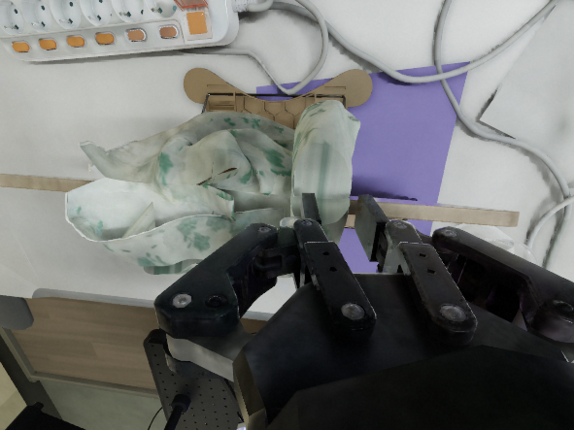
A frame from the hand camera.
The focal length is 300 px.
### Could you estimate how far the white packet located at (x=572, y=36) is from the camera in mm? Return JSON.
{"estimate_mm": 351}

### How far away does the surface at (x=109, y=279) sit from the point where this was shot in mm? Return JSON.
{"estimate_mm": 591}

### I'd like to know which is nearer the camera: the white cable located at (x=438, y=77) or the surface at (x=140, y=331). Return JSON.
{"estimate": "white cable located at (x=438, y=77)"}

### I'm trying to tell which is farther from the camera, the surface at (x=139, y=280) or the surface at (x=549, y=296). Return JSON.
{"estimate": "surface at (x=139, y=280)"}

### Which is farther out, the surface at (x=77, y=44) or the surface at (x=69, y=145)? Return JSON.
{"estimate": "surface at (x=69, y=145)"}

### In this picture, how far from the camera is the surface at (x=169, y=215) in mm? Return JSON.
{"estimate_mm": 204}

